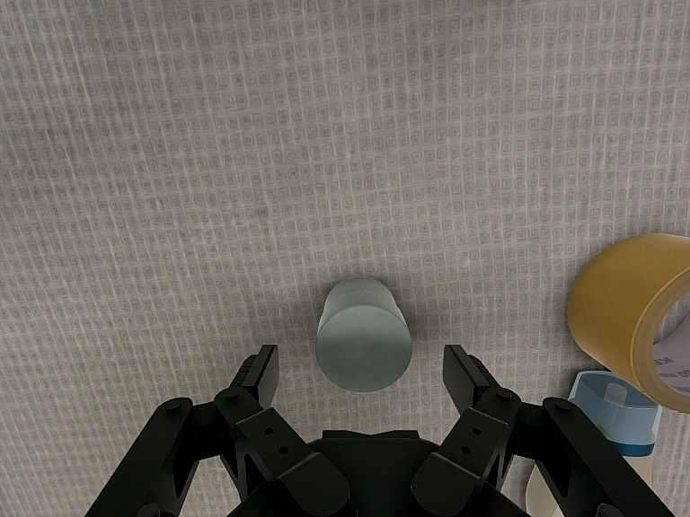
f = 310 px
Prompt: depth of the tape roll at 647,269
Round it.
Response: Its depth is about 0.17 m.

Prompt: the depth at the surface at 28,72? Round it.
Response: I'd estimate 0.18 m.

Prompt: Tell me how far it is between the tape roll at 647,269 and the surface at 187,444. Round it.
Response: Around 0.24 m, point to point.

